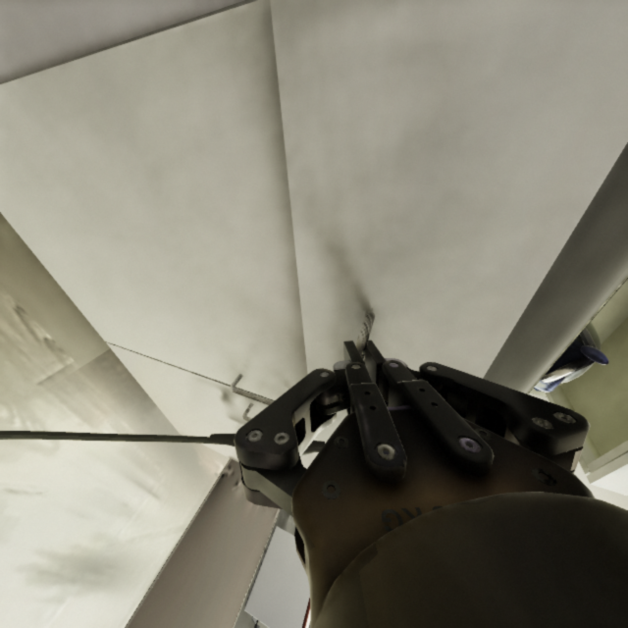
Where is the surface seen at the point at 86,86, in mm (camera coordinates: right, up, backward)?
(-195, 195, -191)

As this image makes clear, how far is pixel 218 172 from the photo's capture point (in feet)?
0.626

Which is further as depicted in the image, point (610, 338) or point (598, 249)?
point (610, 338)

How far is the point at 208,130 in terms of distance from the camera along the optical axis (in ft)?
0.572

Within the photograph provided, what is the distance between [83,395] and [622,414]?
4.782ft

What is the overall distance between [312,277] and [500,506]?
0.154 meters

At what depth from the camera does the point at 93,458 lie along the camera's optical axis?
0.658 m

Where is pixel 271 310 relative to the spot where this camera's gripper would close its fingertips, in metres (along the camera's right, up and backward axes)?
(-0.084, 0.033, -0.094)

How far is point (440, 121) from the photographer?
0.101m

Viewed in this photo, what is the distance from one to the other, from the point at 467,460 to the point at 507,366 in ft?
0.537

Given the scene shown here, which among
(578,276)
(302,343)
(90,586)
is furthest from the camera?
(90,586)

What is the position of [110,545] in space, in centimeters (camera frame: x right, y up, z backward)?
(-68.5, -77.7, -75.1)

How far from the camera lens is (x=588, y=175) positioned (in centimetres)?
9.4

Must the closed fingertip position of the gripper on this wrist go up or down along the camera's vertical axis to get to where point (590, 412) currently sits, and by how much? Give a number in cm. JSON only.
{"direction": "down", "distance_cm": 27.6}

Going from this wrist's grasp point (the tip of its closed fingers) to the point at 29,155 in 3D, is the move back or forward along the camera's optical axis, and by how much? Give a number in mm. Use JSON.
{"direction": "forward", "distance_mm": 97}

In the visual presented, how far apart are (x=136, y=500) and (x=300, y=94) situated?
48.59 inches

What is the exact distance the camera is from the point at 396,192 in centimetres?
12.2

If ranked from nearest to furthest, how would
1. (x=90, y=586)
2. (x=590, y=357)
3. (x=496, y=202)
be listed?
(x=496, y=202) → (x=590, y=357) → (x=90, y=586)

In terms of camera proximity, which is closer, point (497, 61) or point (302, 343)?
point (497, 61)

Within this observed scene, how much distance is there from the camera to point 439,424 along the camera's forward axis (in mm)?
76

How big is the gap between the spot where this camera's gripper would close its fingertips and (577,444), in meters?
0.110

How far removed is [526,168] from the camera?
0.326 feet

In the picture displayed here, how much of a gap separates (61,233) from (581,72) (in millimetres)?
547

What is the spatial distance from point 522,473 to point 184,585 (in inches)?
73.99

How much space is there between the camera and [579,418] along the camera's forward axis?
0.080 meters

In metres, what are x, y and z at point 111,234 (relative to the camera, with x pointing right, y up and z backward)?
(-0.267, 0.106, -0.295)

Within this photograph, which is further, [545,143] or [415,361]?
[415,361]
